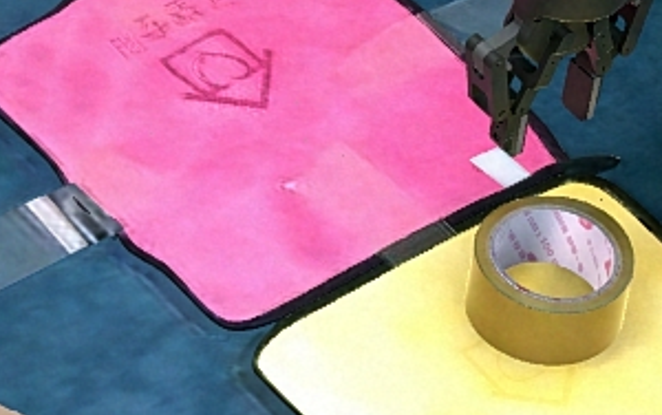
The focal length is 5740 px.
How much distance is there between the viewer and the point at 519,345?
3547mm

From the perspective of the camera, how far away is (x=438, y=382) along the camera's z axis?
11.602 ft

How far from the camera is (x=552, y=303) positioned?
3526 mm

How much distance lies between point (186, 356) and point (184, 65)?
0.829ft

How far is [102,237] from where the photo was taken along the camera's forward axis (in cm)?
359.1

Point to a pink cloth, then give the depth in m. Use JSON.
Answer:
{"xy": [287, 153], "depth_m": 3.660}

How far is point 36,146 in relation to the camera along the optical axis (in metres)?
3.637

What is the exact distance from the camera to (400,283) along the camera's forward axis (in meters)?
3.592

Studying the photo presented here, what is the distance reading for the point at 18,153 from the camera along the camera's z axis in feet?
11.931

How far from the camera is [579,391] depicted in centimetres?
354.5

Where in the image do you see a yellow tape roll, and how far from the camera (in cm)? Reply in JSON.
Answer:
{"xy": [561, 325], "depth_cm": 352.9}

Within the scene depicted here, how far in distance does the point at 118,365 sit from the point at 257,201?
169 mm

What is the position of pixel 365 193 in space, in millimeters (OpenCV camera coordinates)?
(22, -9, 3643)

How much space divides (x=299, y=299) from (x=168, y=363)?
0.326ft

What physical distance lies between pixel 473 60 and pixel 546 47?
0.154ft

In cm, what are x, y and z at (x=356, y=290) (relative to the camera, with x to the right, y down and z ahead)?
(1.6, 5.2, 358.3)
